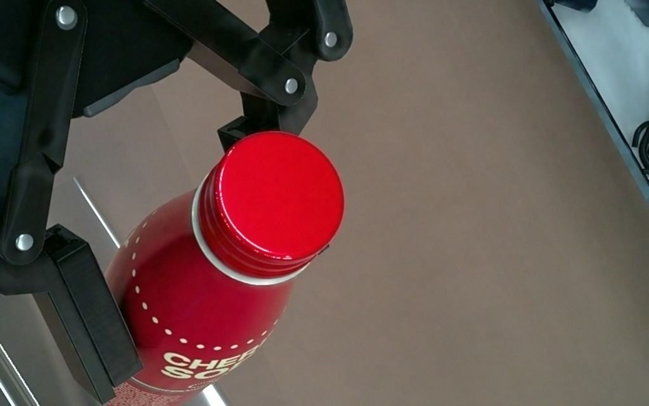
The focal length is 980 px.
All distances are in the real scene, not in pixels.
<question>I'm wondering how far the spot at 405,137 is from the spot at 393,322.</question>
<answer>roughly 4.6 in</answer>
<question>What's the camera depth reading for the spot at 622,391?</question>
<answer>roughly 22.5 in</answer>
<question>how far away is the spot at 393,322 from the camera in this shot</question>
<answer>roughly 21.5 in</answer>
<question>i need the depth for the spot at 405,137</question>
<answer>roughly 23.4 in</answer>
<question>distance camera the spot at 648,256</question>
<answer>roughly 23.7 in</answer>
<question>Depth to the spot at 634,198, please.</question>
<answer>roughly 24.0 in</answer>
